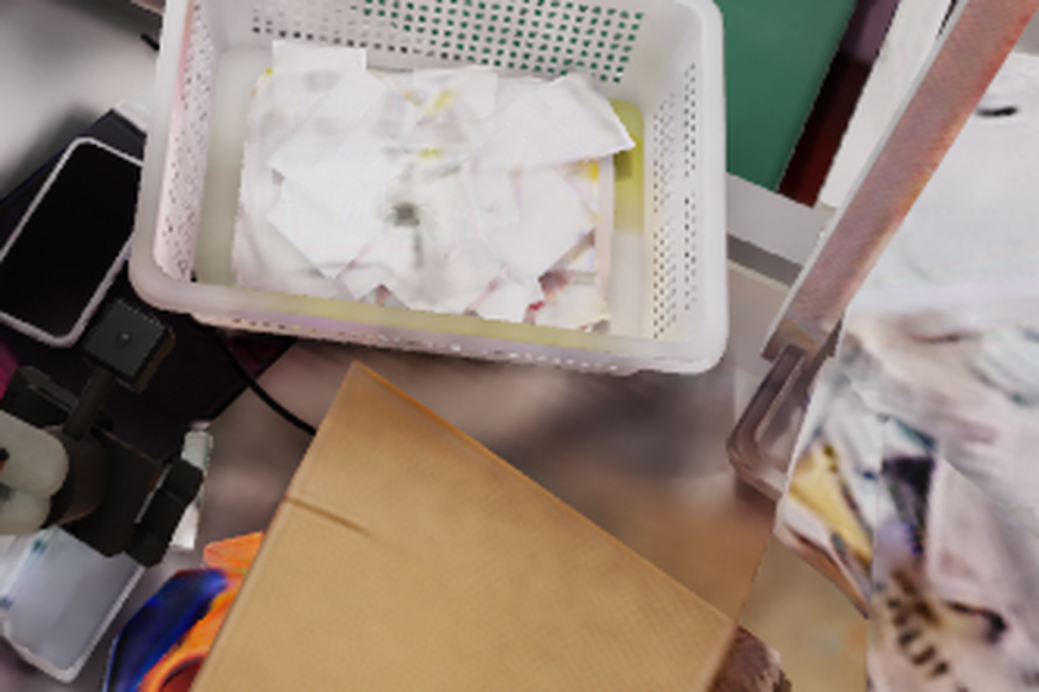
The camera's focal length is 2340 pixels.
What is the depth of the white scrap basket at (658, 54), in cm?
161.9
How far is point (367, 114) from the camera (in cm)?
170.5
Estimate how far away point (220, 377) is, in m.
1.629
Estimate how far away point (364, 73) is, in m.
1.719
